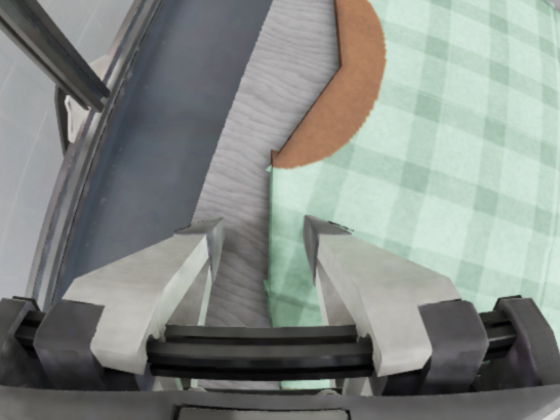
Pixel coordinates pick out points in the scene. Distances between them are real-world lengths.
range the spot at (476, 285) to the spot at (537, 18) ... 19.2 centimetres
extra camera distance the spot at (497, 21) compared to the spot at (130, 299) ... 11.9 centimetres
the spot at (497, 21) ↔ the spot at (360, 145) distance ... 13.9 centimetres
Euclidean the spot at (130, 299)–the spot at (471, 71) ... 20.9 centimetres
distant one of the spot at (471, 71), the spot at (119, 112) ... the spot at (119, 112)
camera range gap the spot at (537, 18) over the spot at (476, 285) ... 2.9 centimetres
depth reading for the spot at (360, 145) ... 18.4 centimetres
